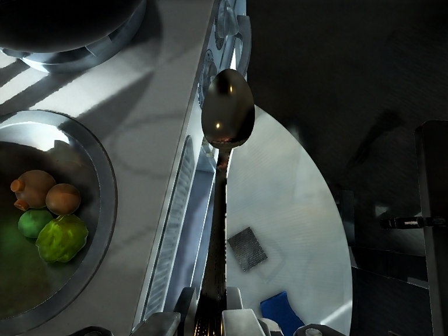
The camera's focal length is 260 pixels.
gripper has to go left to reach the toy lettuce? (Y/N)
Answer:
Y
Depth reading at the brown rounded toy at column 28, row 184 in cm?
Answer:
About 22.4 centimetres
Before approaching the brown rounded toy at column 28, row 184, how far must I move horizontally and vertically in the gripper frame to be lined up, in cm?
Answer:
Left by 16.3 centimetres, up by 6.4 centimetres
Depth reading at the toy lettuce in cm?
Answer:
About 21.7 centimetres
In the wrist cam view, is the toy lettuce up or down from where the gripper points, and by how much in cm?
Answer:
Up by 1.7 centimetres
